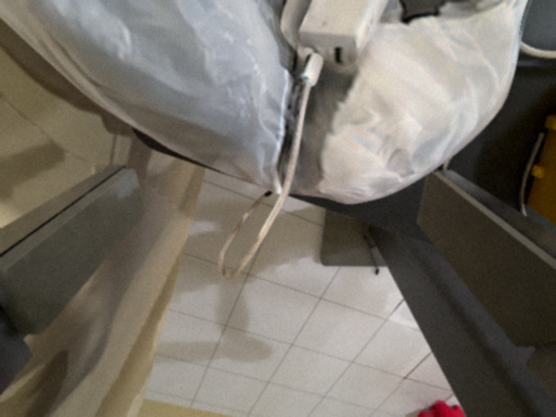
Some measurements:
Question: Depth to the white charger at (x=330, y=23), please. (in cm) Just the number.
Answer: 12.6

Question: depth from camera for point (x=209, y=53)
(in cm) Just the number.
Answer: 8.6

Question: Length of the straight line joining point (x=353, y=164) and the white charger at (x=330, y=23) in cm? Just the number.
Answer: 6.4

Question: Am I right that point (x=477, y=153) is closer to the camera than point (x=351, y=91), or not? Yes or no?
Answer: no

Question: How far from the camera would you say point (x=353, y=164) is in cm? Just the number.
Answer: 12.9

